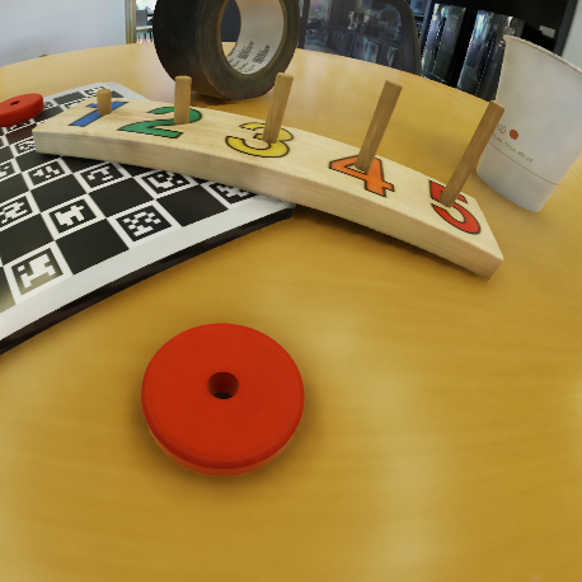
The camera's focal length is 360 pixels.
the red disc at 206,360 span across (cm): 4
